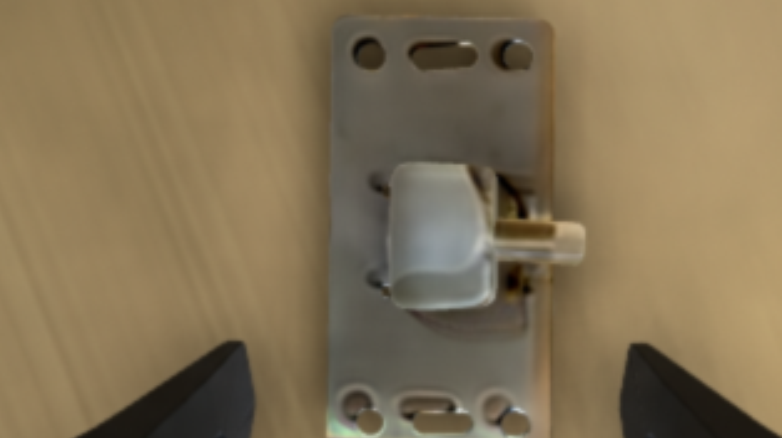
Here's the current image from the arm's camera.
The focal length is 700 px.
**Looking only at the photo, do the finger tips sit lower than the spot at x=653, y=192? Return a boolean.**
True.

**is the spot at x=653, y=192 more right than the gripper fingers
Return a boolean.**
True

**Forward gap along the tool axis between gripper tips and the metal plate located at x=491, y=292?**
About 5 mm.

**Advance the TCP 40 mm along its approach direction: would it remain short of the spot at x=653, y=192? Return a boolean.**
False

